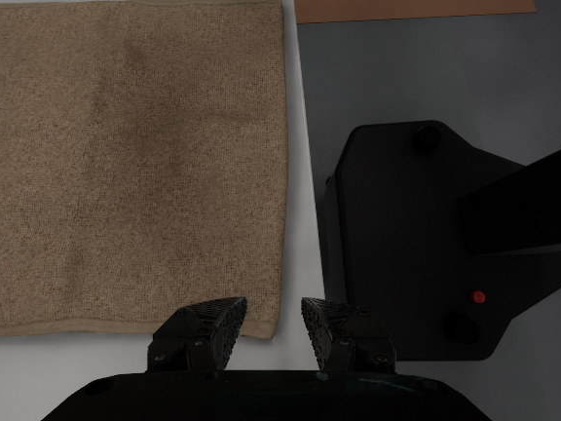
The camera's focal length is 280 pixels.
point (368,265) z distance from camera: 69.5 cm
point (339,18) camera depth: 126.7 cm
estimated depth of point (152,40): 28.5 cm
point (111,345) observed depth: 22.3 cm
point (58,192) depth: 22.9 cm
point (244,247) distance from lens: 23.4 cm
